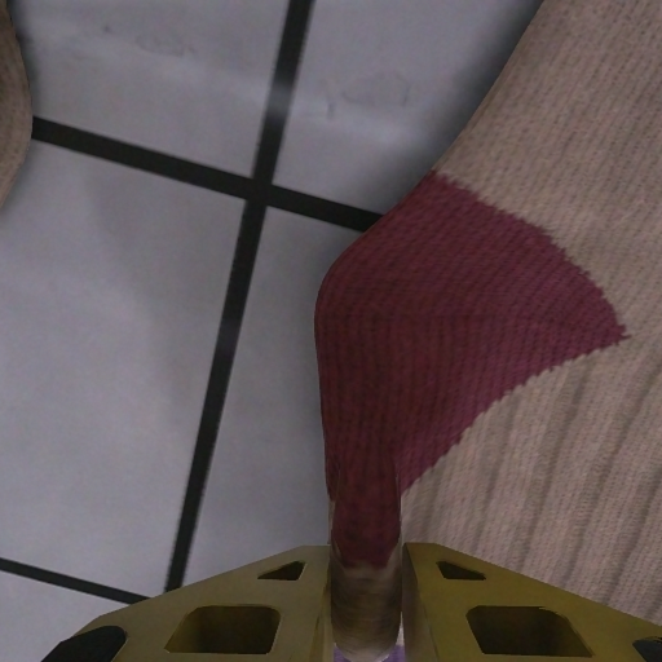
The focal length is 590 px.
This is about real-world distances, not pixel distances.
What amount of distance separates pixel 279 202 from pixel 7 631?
12.7 centimetres

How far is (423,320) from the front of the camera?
0.089 m

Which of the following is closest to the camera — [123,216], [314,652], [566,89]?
[314,652]

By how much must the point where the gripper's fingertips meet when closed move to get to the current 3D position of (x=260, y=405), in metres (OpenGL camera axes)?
(-0.020, 0.022, -0.026)

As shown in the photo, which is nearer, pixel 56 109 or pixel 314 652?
pixel 314 652

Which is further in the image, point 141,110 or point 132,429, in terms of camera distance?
point 132,429

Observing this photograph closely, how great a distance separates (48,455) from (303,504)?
55mm

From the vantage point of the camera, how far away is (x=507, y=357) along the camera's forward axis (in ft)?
0.312

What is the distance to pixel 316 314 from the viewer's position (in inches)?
3.54

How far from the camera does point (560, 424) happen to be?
104 millimetres

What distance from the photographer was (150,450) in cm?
12.4

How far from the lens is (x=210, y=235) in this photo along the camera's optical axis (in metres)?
0.106

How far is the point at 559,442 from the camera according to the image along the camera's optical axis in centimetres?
10.5

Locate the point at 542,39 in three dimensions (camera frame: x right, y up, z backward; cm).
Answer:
(3.0, 4.1, -8.3)

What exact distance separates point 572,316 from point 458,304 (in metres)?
0.021

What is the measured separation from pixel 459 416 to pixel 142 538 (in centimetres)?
8.1

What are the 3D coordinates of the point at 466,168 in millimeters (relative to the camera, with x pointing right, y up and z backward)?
(20, 24, -87)

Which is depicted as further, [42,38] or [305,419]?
[305,419]

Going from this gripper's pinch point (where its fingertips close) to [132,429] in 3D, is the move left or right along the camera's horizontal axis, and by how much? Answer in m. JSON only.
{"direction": "left", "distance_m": 0.047}

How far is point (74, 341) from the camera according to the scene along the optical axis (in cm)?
11.6

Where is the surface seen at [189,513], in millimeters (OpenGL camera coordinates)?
(-31, -40, -129)

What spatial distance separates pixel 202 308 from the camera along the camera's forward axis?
111 mm

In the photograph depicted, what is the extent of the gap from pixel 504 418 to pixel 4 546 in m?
0.116

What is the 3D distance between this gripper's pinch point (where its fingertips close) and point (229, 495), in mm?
44

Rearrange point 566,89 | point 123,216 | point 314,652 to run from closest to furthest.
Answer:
point 314,652, point 566,89, point 123,216

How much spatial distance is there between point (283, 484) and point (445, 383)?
0.050 metres

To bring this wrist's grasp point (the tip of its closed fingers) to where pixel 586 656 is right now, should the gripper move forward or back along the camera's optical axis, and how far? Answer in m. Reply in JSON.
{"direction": "back", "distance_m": 0.034}
